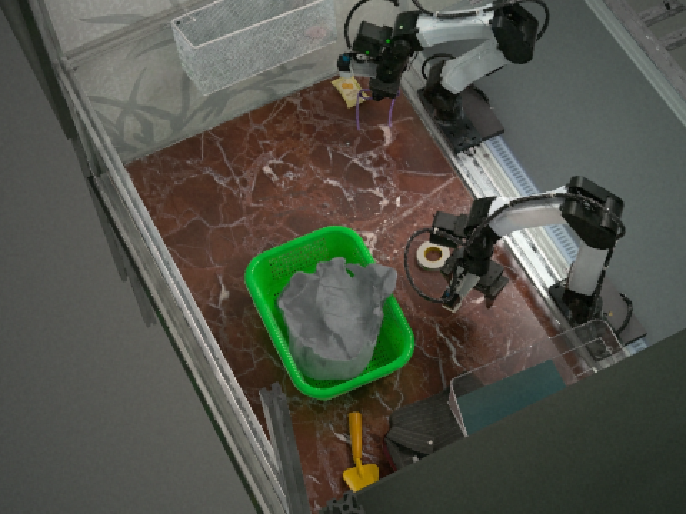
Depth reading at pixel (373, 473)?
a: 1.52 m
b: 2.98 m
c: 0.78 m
b
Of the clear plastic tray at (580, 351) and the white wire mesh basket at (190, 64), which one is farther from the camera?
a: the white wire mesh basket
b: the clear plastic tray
a
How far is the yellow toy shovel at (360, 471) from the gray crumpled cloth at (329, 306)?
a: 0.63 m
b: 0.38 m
b
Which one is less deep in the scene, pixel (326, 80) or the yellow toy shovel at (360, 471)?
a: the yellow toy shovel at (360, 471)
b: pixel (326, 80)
a
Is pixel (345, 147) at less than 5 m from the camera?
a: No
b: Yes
b
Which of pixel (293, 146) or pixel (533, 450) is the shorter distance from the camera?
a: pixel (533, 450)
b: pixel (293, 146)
a
